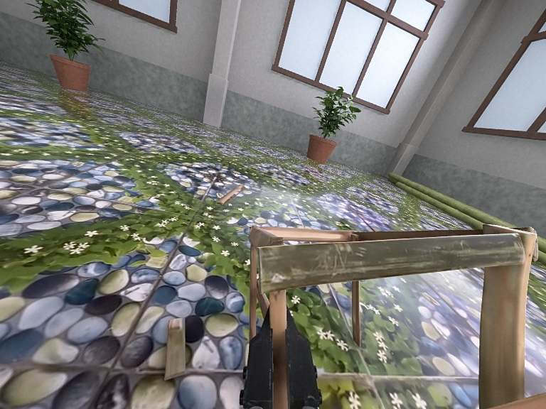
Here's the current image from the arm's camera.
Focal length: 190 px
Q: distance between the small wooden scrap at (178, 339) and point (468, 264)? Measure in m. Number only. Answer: 0.366
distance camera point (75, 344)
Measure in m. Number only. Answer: 0.264
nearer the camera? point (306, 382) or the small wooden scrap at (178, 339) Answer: point (306, 382)
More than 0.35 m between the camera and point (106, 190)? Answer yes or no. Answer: yes
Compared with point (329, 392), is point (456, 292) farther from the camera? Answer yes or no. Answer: yes
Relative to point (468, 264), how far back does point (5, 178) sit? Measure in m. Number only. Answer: 0.375
